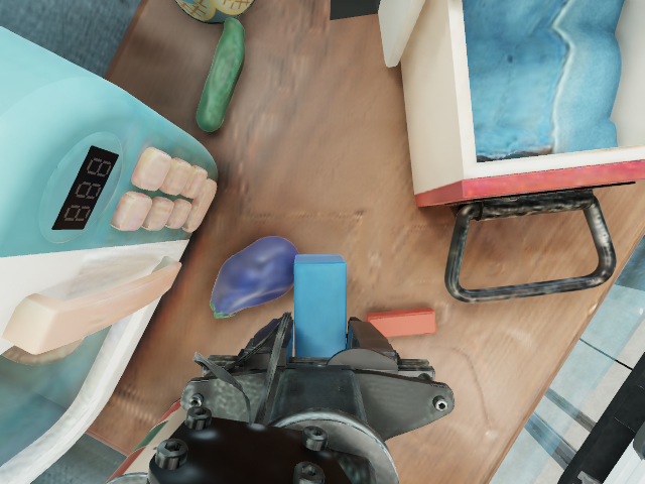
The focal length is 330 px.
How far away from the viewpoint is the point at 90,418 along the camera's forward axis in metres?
0.222

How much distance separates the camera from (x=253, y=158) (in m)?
0.237

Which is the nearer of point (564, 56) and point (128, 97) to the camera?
point (128, 97)

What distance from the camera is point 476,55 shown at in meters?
0.184

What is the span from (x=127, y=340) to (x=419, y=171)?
0.742ft

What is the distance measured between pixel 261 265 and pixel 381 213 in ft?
0.312

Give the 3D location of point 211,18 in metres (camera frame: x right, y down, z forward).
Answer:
(-0.077, -0.155, 0.225)

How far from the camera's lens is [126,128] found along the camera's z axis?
122mm

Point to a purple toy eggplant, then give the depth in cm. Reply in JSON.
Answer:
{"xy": [256, 284], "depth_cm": 20.2}

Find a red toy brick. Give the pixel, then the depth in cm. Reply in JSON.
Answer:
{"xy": [394, 328], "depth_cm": 23.0}

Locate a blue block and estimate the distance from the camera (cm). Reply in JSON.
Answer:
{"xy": [324, 294], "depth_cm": 17.5}

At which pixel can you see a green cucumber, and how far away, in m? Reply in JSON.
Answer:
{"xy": [215, 82], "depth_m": 0.217}

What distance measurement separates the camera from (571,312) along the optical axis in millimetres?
238

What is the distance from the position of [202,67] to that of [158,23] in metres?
0.043

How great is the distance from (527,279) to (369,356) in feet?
0.558

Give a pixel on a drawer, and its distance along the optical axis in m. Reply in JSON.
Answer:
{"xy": [440, 23], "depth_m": 0.154}

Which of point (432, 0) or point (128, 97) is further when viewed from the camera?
point (432, 0)

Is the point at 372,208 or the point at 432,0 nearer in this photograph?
the point at 432,0

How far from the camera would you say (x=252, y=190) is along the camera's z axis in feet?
0.781

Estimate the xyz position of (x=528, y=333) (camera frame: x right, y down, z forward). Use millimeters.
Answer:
(152, 67, 240)

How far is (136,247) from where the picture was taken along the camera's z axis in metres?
0.170

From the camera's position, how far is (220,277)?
217 mm
